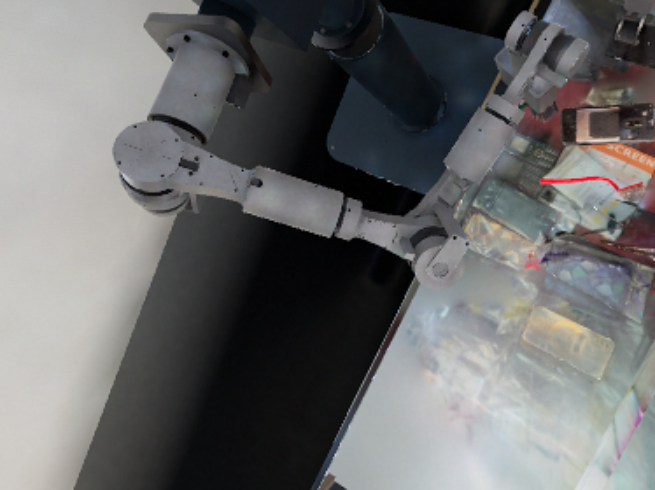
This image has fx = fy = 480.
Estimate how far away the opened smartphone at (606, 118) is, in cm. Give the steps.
Physical size ~ 7.1 cm
Opposite edges: (606, 105), (608, 143)
Size in the image = sqrt((608 - 606)**2 + (143 - 105)**2) = 38 px
Distance from the camera = focal length * physical size / size in the image = 480 * 7.1 / 38 = 89.7 cm
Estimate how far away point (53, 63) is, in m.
1.456
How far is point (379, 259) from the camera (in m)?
1.825
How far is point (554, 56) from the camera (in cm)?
57.2
